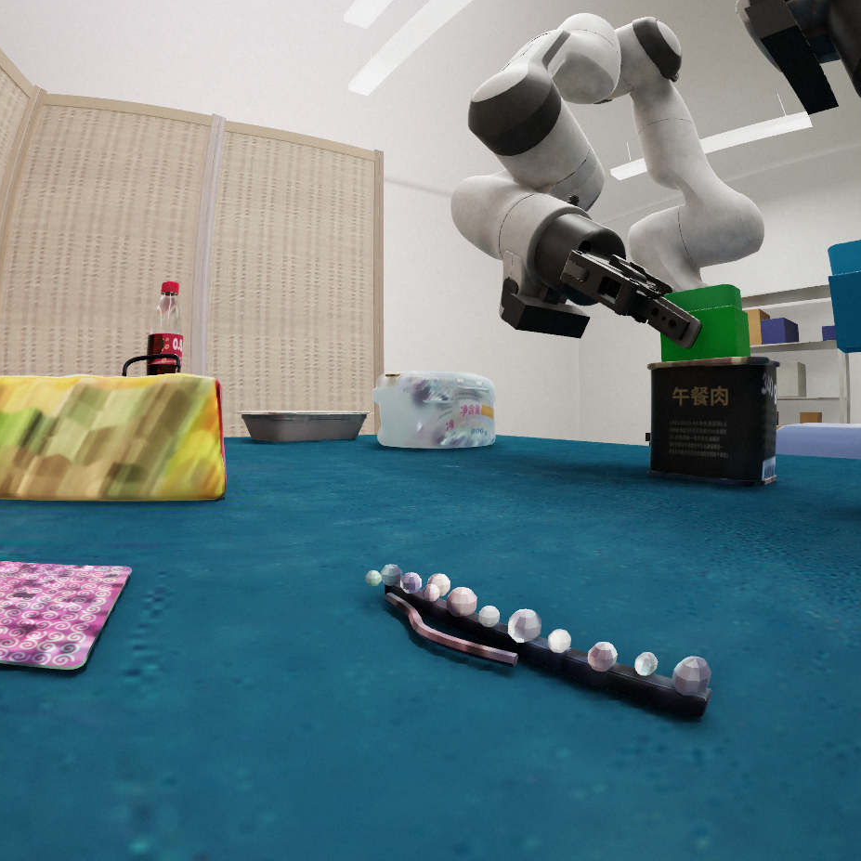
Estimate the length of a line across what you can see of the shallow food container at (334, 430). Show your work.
Actual span ≈ 17.7 cm
Edges: (247, 428), (361, 428)
Apparent span = 361 − 247 = 114 px
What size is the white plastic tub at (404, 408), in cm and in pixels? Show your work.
Actual span ≈ 15.2 cm
Edges: (380, 409), (494, 409)
Apparent span = 494 − 380 = 114 px
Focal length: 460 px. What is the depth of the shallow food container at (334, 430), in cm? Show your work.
Depth = focal length × actual span ÷ apparent span = 460 × 17.7 ÷ 114 = 71.4 cm
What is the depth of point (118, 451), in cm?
19.7
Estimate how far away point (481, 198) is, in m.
0.435
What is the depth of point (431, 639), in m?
0.081
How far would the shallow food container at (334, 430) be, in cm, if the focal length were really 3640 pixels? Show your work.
Depth = focal length × actual span ÷ apparent span = 3640 × 17.7 ÷ 114 = 565.2 cm
